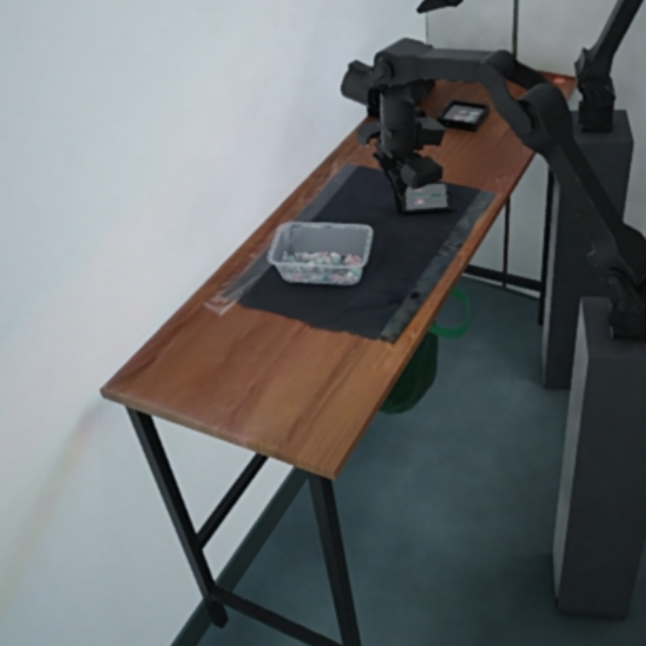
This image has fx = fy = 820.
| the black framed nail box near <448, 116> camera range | 175 cm |
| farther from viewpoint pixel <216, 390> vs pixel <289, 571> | pixel <289, 571> |
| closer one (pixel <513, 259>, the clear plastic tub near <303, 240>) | the clear plastic tub near <303, 240> |
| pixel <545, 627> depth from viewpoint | 167 cm |
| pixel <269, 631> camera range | 174 cm |
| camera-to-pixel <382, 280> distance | 139 cm |
